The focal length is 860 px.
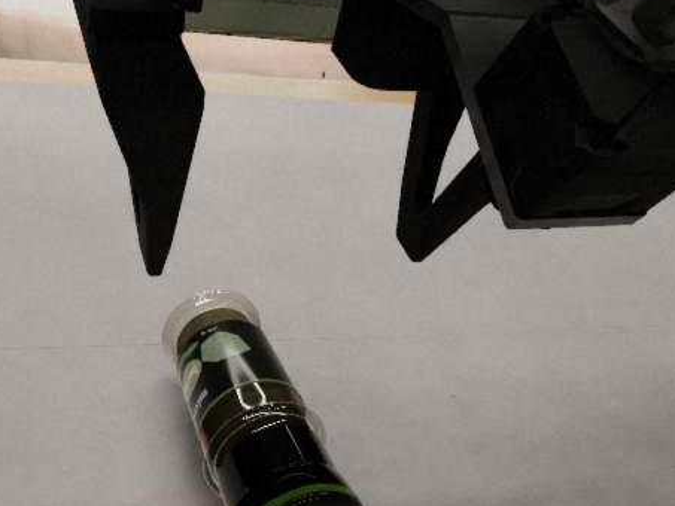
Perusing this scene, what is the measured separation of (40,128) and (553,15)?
45.2 cm

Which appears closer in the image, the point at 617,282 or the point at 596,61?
the point at 596,61

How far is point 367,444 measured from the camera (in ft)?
1.07

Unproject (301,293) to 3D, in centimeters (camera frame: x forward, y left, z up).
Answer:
(41.0, 1.7, -2.0)

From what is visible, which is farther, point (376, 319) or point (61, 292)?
point (376, 319)

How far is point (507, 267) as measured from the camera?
0.47 metres

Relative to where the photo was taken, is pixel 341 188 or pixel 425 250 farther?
pixel 341 188

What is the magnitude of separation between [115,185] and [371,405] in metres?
0.21

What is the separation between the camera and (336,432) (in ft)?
1.08

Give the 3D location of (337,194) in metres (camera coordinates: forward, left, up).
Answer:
(0.513, 0.000, 0.035)

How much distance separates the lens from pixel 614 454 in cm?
34.9

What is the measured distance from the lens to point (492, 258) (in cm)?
47.7

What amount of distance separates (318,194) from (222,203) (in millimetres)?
62

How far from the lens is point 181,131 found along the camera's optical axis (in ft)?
0.58

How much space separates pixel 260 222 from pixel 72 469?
8.03 inches

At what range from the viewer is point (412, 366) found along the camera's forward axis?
1.231 ft

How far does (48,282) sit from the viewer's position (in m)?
0.38
